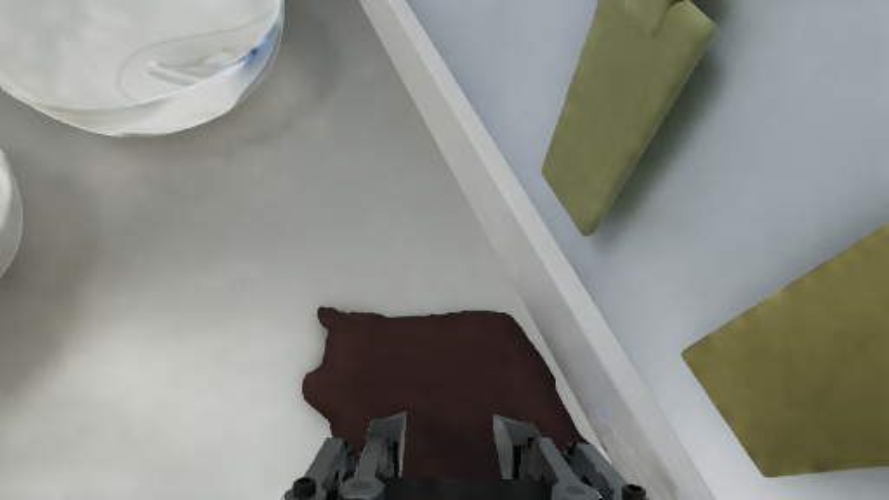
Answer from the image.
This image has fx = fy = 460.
In the comparison of the surface at (433, 381) and the surface at (144, 49), the gripper's nearest is the surface at (433, 381).
Relative to the end effector, the surface at (84, 103) falls on the left.
The gripper's remaining advance to be level with the surface at (84, 103) is 103 mm.
